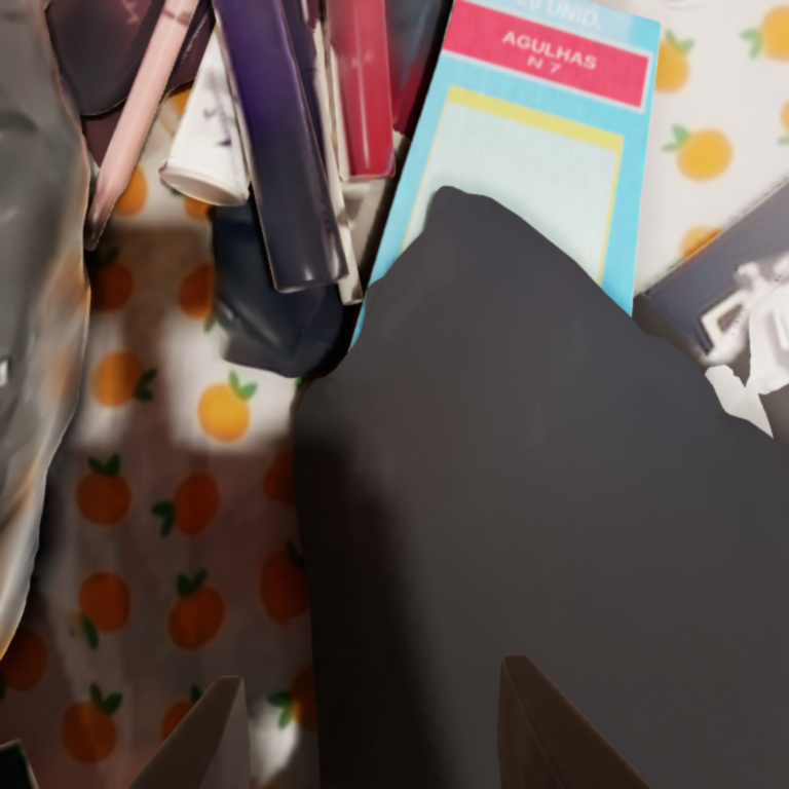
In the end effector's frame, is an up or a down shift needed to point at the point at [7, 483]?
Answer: down
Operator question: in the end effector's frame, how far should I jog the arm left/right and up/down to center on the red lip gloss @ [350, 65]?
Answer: 0.3 cm to the left, 5.2 cm up
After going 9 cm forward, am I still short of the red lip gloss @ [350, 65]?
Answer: yep
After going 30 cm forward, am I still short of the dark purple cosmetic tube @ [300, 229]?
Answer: nope
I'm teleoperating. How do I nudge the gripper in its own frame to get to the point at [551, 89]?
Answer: 5.6 cm to the right, 4.5 cm up, 19.7 cm forward
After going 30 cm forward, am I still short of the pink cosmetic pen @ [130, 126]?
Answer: nope
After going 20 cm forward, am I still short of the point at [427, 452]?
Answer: nope
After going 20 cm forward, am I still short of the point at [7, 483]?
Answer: nope
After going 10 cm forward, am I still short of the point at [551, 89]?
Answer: yep
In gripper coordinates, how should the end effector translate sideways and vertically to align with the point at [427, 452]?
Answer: 1.6 cm to the right, 3.8 cm down
